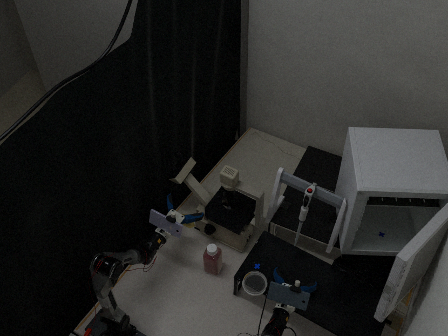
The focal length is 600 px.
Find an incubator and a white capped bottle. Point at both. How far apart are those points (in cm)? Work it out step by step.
Incubator: pixel (377, 173), depth ≈ 205.7 cm
White capped bottle: pixel (215, 263), depth ≈ 235.2 cm
Offset in the image plane ≈ 67.3 cm
Depth offset = 235.2 − 205.7 = 29.5 cm
Distance = √(offset in the image plane² + depth offset²) = √(67.3² + 29.5²) = 73.5 cm
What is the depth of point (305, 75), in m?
2.510
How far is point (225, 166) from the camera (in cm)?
225.6
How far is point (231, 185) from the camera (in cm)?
225.5
